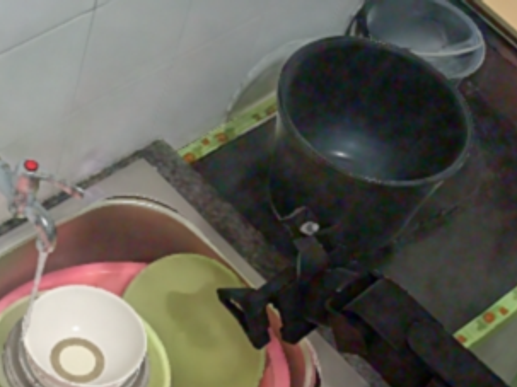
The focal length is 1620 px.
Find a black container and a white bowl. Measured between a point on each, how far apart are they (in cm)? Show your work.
Black container: at (340, 94), depth ≈ 195.9 cm
White bowl: at (63, 341), depth ≈ 175.6 cm
Gap in the image plane ≈ 44.0 cm
Depth gap = 195.9 - 175.6 = 20.3 cm
Straight-line distance = sqrt(gap in the image plane^2 + depth gap^2) = sqrt(44.0^2 + 20.3^2) = 48.5 cm
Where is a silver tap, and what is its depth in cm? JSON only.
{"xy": [2, 179], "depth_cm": 158.2}
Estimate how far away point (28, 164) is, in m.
1.543
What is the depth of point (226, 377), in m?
1.819
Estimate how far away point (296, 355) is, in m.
1.806
